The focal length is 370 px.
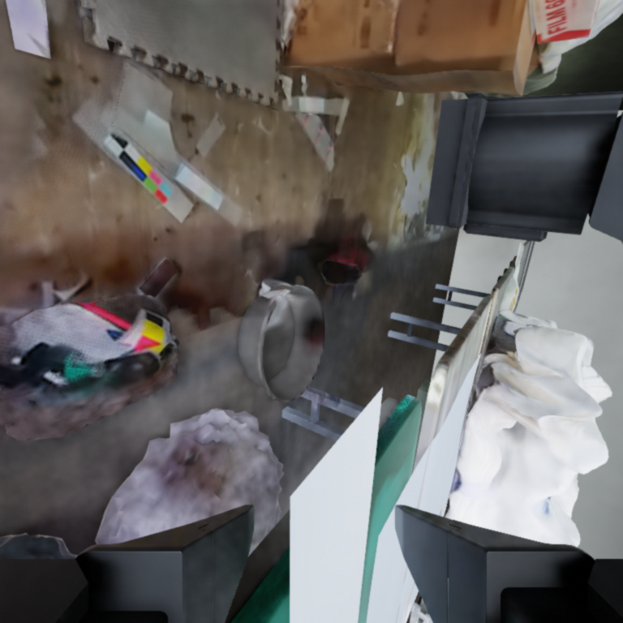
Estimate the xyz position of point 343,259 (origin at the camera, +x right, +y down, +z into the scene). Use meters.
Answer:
(0.165, -0.265, 1.911)

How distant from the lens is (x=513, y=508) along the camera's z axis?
31.49 inches

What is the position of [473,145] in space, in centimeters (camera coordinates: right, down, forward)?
(8.0, -8.2, 18.4)

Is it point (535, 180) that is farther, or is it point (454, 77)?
point (454, 77)

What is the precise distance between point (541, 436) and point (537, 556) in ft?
2.466

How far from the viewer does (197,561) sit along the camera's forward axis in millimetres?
102

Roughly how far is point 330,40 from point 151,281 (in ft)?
2.912

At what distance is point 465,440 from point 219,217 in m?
0.896

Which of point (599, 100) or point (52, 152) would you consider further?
point (52, 152)

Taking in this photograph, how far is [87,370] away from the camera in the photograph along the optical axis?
77.5cm

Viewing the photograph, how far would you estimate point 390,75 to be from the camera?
3.442ft

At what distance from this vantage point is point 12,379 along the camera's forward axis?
0.696 m

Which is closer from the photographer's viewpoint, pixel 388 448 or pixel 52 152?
pixel 388 448

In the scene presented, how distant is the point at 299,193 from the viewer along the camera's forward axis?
57.38 inches

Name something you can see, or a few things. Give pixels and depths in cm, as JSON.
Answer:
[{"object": "gray basin", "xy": [278, 337], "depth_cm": 154.7}, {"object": "gray foam floor tile", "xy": [237, 51], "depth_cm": 102.7}, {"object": "thin flat sheet", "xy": [318, 501], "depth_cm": 17.1}]

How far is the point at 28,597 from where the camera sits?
0.077 meters

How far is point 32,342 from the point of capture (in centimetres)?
71.5

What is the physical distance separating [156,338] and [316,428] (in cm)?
97.1
